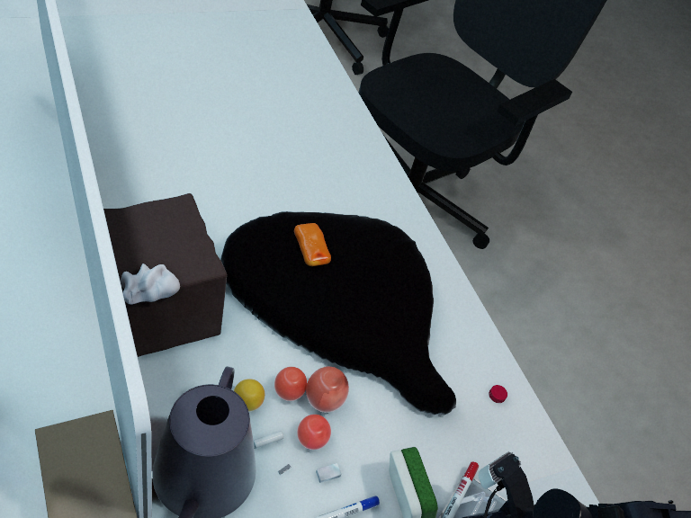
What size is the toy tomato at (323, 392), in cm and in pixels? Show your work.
Actual size: about 7.3 cm
Edge pixels: (311, 405), (343, 373)
Size in the image = sqrt((343 - 311)^2 + (405 - 373)^2) = 45 px
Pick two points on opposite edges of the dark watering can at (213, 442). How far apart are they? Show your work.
Actual size: about 13.2 cm
Edge pixels: (158, 448), (252, 439)
Size in the image = sqrt((252 - 158)^2 + (448 - 439)^2) = 94 px
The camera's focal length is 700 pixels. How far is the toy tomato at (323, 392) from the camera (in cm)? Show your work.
Distance from the camera = focal length * actual size / size in the image = 700 * 7.3 / 45 = 113.6 cm
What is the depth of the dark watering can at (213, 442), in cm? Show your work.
Distance from the camera = focal length * actual size / size in the image = 700 * 13.2 / 94 = 98.3 cm
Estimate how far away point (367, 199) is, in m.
1.52
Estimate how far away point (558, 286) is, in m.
2.50
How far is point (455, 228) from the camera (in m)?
2.59
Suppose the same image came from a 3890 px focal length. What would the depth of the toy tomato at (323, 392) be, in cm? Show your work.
Distance from the camera = focal length * actual size / size in the image = 3890 * 7.3 / 45 = 631.0 cm
